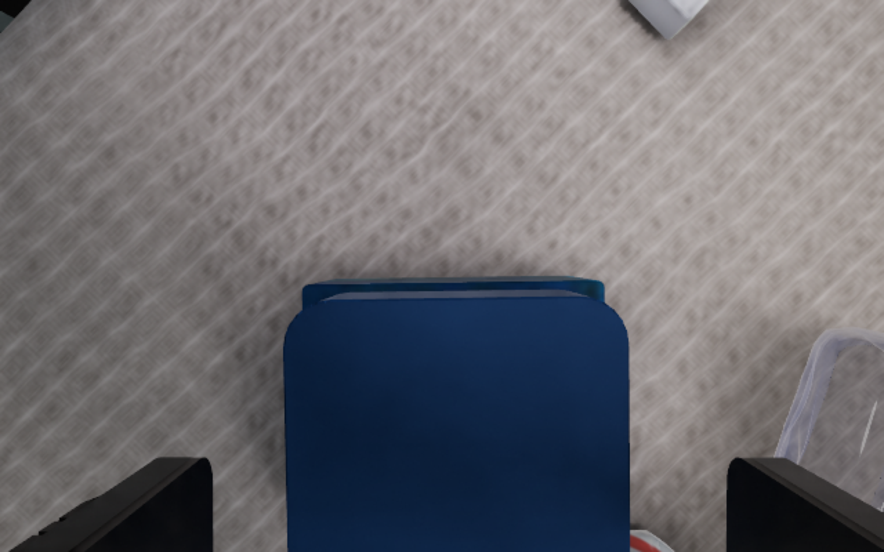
Are my finger tips less than 4cm off from point (507, 392)? Format: JSON

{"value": true}

Point (93, 428): still ahead of the fingertips after they advance 3cm in the direction they face? Format: JSON

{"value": true}

How far away is point (654, 260) from the hand's fingertips, in cm? Format: JSON

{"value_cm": 9.5}

Which way is point (93, 428), left or right of the gripper jaws? Format: JSON

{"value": "left"}

